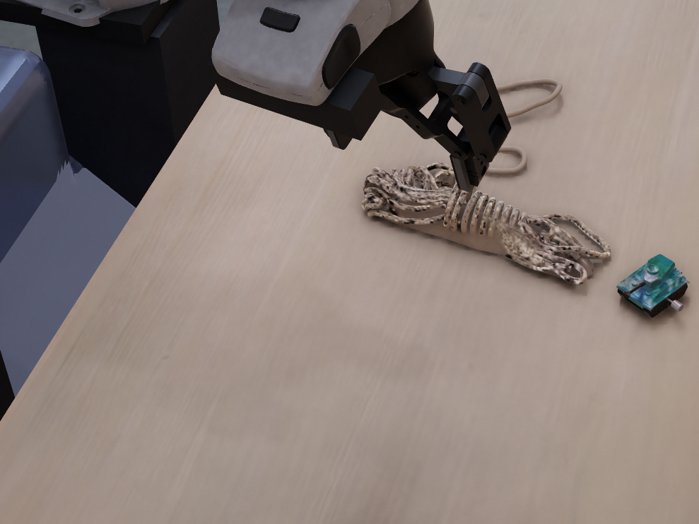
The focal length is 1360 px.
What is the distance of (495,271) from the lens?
1093mm

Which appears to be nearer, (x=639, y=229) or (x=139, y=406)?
(x=139, y=406)

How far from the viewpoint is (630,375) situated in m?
1.01

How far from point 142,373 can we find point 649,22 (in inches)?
24.98

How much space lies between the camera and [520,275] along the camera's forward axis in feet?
3.57

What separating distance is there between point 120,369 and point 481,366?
0.896 feet

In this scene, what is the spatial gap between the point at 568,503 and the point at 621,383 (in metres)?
0.12

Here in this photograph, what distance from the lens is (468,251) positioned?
111.1 cm

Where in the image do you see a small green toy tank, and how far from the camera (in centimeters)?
(650, 296), 104.2 centimeters

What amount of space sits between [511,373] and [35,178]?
0.54 meters

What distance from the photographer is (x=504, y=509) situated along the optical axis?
92.8cm

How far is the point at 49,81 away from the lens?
50.96 inches

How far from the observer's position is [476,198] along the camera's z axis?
1.10m

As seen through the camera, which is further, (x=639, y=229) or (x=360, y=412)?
(x=639, y=229)

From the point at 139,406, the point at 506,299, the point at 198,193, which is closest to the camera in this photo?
the point at 139,406

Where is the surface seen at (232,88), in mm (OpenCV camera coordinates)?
(-63, -93, 724)

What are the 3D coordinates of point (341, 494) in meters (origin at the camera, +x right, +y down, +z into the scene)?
(-0.006, 0.161, 0.940)

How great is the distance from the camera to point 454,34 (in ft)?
4.37
